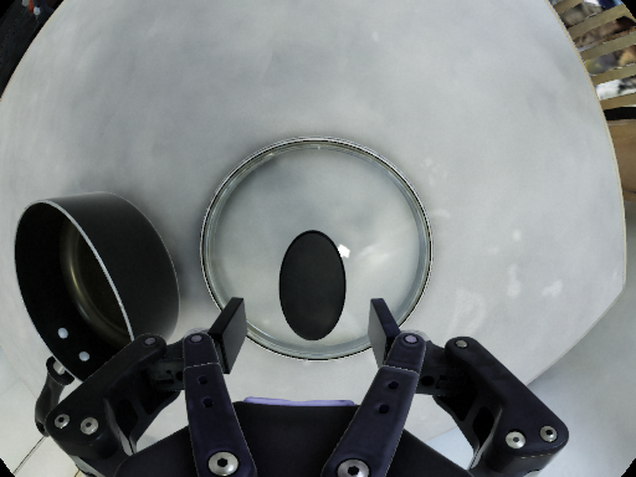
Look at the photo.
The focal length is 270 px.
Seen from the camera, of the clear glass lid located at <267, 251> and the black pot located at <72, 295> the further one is the black pot.
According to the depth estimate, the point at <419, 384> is 83 mm from the camera.
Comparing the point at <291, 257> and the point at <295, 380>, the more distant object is the point at <295, 380>.
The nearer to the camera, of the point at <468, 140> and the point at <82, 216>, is the point at <82, 216>.
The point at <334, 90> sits 167 mm from the camera.
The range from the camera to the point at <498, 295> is 200 mm.
